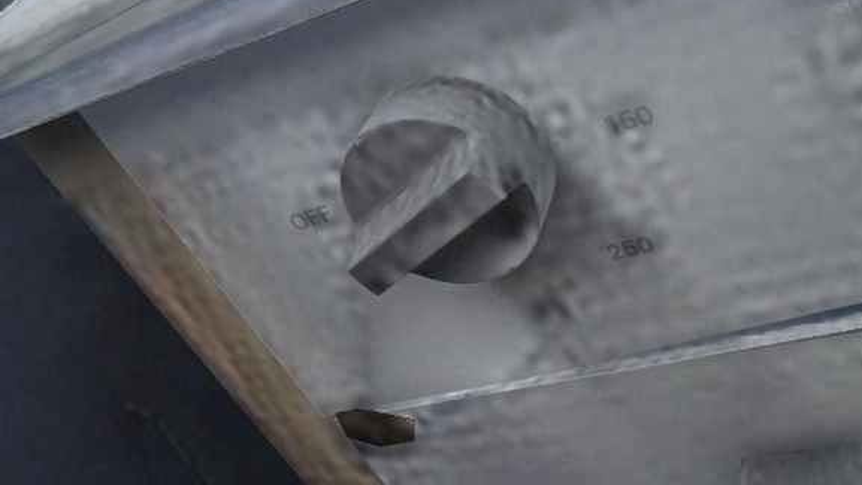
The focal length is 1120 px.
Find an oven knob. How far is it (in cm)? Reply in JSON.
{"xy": [419, 202], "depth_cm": 20.1}
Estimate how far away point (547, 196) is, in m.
0.208
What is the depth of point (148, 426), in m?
0.406
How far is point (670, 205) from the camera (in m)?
0.211
